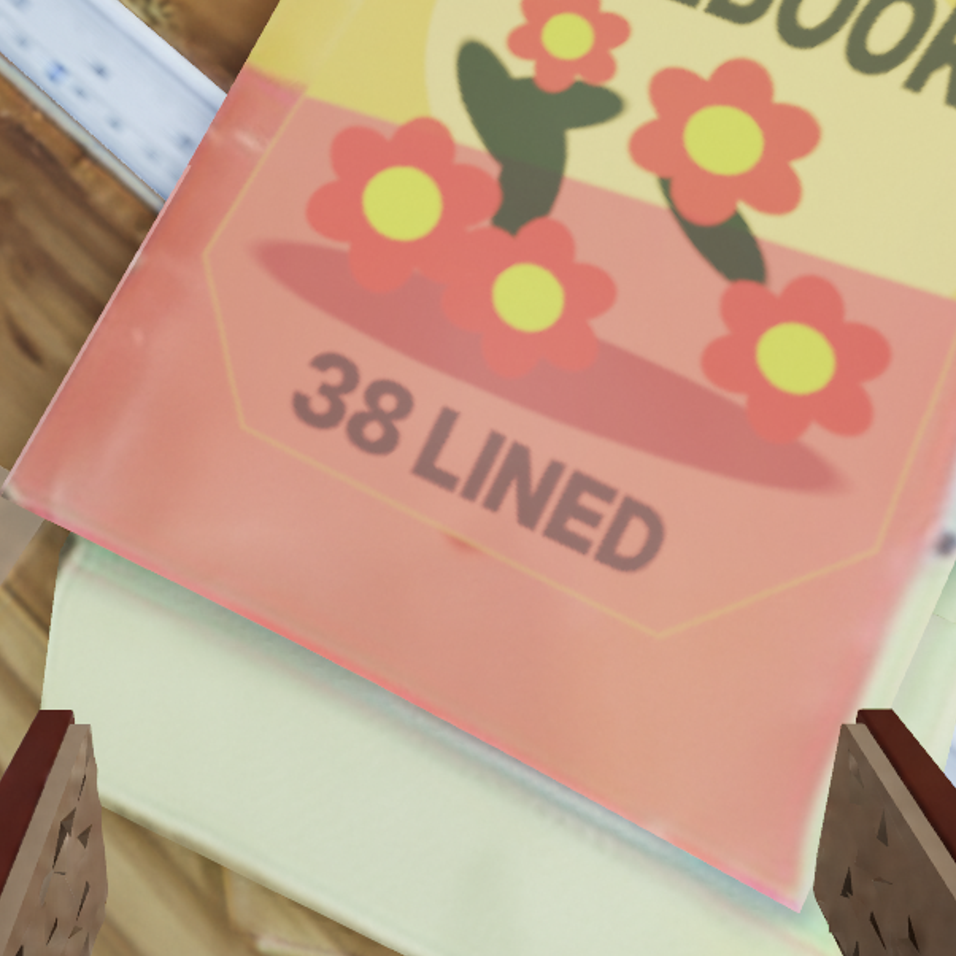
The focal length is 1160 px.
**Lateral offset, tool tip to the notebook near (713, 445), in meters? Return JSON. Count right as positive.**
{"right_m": 0.052}

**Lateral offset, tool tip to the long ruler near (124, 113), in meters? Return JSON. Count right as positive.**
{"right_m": -0.061}

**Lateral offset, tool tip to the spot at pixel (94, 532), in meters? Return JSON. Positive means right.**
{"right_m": -0.062}

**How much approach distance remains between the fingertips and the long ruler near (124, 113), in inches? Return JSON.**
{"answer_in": 6.0}

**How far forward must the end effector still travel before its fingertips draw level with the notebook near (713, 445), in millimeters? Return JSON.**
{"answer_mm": 93}

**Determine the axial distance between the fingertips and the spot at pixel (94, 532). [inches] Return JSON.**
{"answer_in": 3.9}

